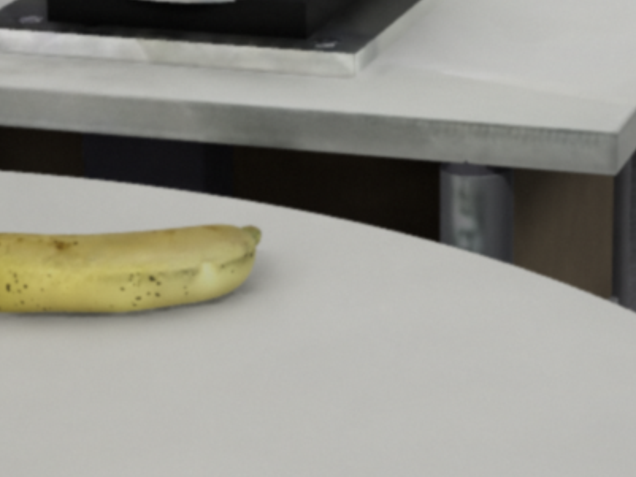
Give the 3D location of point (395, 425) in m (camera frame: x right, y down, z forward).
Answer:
(0.034, 0.082, 1.299)

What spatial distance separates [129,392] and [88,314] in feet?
0.368

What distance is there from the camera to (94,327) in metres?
1.429

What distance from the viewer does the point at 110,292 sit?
1.436m

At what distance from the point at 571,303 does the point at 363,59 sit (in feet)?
1.175

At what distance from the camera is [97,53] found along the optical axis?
1.804 meters

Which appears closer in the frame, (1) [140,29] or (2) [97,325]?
(2) [97,325]

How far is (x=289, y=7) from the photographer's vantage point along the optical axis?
1782 mm

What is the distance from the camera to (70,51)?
5.937ft

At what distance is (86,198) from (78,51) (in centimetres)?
19.8

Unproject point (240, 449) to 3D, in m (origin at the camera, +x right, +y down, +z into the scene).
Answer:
(-0.034, 0.091, 1.275)

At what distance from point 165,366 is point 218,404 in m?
0.057

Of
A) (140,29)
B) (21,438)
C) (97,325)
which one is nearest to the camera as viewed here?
(21,438)

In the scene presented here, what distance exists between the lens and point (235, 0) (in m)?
1.792

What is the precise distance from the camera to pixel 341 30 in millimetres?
1803

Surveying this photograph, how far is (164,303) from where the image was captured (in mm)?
1447
